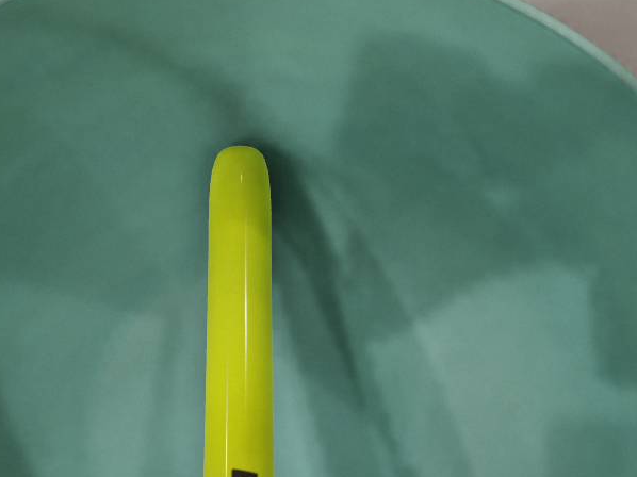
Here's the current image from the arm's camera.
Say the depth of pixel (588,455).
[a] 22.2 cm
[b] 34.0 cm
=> [a]
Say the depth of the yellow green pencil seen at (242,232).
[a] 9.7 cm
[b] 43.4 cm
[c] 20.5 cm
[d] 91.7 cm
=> [c]
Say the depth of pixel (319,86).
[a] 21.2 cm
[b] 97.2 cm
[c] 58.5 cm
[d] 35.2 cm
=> [a]
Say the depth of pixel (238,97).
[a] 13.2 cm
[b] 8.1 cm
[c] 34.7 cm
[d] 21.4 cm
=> [d]
